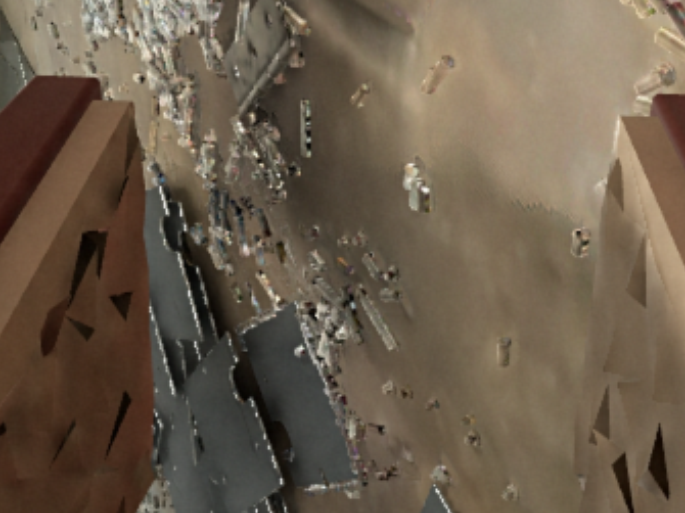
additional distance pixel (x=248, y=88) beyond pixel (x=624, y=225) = 33.7 centimetres
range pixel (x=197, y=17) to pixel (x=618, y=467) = 37.5 centimetres
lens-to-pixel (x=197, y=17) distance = 42.1 centimetres
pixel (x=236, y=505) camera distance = 51.7 centimetres
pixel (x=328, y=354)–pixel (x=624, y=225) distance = 34.6 centimetres
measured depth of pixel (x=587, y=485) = 7.0 centimetres
